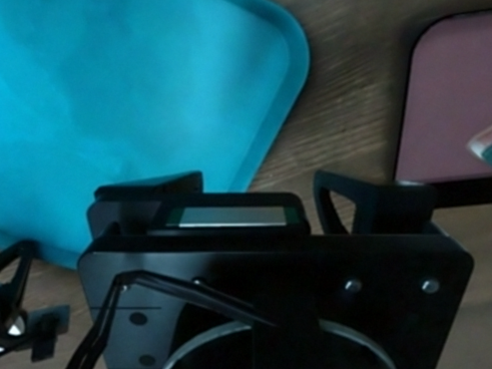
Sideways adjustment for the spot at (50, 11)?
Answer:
Roughly 17.2cm to the left.
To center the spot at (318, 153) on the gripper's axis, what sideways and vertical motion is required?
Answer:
Go 6.9cm to the right and 3.2cm down.
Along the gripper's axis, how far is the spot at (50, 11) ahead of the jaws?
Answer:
Still 9.9cm.
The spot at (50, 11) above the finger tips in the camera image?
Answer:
Yes.
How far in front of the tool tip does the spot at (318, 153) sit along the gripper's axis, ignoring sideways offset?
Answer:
Around 11.9cm forward.
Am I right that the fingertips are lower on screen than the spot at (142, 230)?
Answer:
No.
